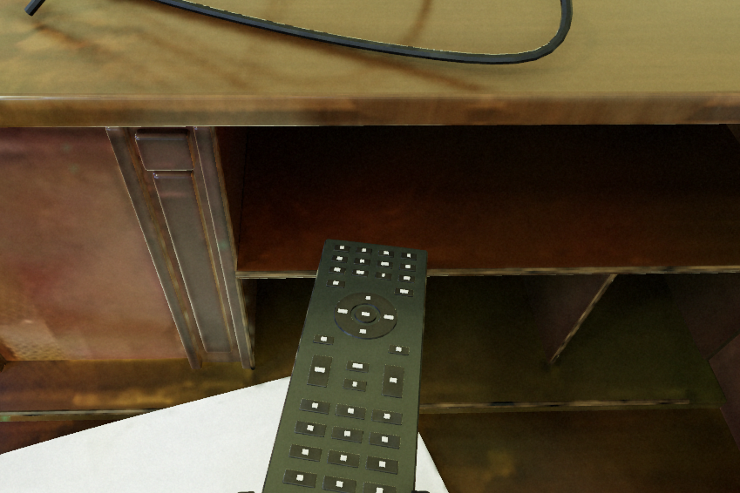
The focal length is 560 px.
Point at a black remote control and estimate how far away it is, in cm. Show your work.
Location: (349, 421)
Opposite edges: (282, 410), (418, 427)
Size in the image = √((418 − 282)² + (427 − 410)²) = 137 px
Physical size ≈ 5.0 cm
Distance from the camera = focal length × physical size ÷ size in the image = 560 × 5.0 ÷ 137 = 20.4 cm
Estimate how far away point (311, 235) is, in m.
0.34
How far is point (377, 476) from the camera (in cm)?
19.2
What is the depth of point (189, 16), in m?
0.27
